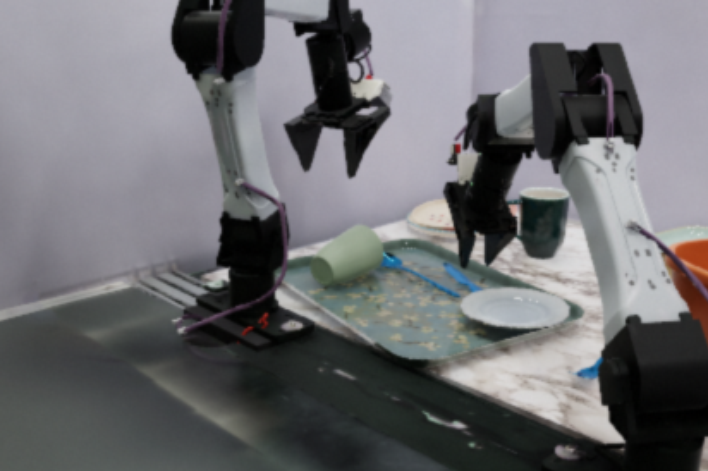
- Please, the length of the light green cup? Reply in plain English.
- It measures roughly 12.0 centimetres.
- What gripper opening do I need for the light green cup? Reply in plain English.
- The light green cup: about 6.8 centimetres.
